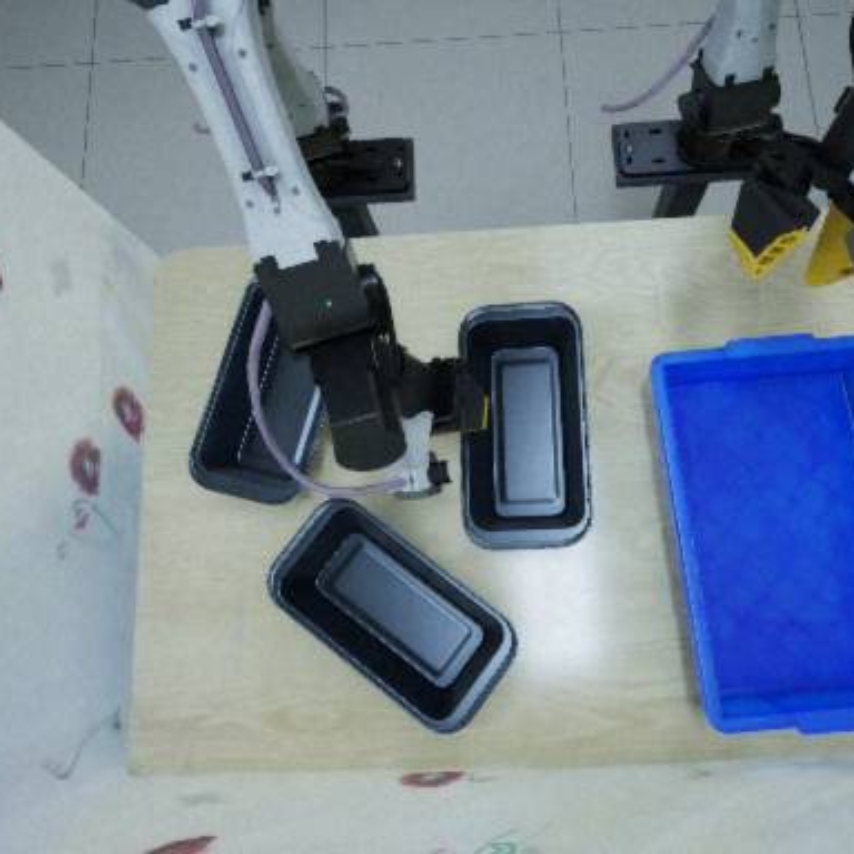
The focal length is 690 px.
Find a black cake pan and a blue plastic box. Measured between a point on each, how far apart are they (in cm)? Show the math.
Black cake pan: at (503, 494), depth ≈ 74.6 cm
Blue plastic box: at (852, 554), depth ≈ 74.8 cm
Offset in the image plane ≈ 38.3 cm
Depth offset = 74.8 - 74.6 = 0.2 cm
Distance = √(offset in the image plane² + depth offset²) = √(38.3² + 0.2²) = 38.3 cm
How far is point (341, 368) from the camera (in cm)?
53.5
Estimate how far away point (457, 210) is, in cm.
166.0
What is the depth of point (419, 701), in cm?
69.3
